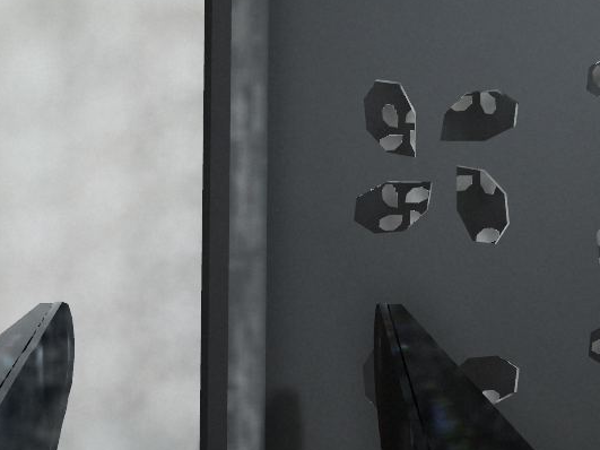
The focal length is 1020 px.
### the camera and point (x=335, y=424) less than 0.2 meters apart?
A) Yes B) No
A)

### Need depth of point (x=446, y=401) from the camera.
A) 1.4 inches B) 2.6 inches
B)

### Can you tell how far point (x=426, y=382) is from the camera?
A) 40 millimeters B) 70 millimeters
B)

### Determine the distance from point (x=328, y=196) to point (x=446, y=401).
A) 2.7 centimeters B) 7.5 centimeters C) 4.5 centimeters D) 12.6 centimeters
C)

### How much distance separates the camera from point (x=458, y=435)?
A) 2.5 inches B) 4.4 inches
A)

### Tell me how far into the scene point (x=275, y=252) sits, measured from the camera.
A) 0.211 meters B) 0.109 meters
B)

